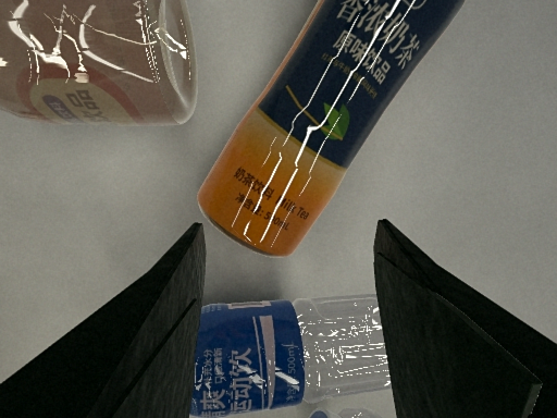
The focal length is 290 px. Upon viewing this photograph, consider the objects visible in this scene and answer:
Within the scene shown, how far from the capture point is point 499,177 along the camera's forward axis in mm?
236

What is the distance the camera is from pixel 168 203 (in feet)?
0.62

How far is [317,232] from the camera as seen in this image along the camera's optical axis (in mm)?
217

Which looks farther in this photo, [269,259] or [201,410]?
[269,259]

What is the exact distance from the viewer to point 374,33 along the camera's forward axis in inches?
4.85

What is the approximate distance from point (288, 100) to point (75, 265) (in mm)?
171

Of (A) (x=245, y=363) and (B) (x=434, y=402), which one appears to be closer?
(B) (x=434, y=402)

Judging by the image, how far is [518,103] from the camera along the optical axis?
21.9 cm

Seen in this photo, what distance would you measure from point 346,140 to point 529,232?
0.23 m

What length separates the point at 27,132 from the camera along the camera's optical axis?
16.2cm

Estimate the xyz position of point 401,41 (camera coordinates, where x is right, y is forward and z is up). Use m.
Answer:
(0.054, 0.127, 0.073)

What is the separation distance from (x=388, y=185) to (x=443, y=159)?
0.153ft

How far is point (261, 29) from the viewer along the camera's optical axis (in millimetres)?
169

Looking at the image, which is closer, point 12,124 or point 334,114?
point 334,114

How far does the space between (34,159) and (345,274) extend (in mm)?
220

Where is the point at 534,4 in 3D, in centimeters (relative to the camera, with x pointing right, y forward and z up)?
(17.4, 19.8, 13.8)

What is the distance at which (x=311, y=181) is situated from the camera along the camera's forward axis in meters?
0.14

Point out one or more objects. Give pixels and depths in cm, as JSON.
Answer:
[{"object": "orange plastic bottle", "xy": [394, 37], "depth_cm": 12.5}]
